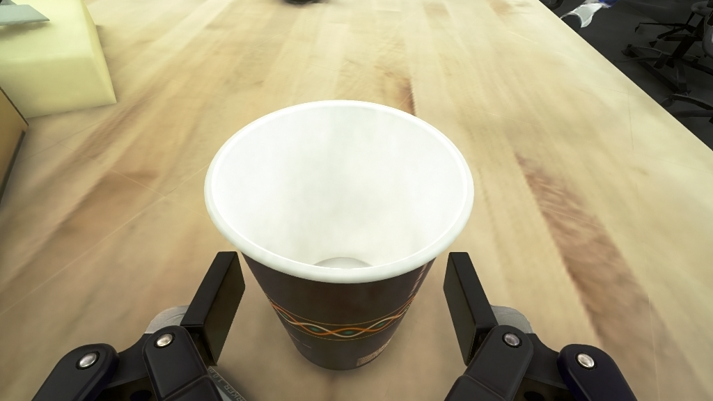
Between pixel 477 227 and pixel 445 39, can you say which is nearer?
pixel 477 227

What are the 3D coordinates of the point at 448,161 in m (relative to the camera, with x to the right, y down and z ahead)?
(0.035, -0.014, 0.127)

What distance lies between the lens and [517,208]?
0.841 ft

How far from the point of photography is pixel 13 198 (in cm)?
24.5

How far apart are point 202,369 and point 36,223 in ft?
0.745

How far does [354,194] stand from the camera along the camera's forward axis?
0.175m

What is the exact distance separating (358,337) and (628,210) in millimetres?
247

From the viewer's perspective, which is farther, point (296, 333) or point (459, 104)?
point (459, 104)

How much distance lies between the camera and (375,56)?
17.59 inches

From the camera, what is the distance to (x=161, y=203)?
0.247 m

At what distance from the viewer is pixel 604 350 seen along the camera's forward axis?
182 mm

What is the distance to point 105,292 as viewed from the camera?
0.196 metres

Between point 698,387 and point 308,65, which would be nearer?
point 698,387

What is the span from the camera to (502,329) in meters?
0.101

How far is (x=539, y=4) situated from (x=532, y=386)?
2.497ft

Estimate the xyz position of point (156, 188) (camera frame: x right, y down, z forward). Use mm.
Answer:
(-152, -9, 258)

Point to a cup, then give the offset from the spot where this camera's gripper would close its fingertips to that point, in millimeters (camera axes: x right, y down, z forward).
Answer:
(351, 274), offset (4, -3, -68)

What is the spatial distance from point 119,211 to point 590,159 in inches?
15.16
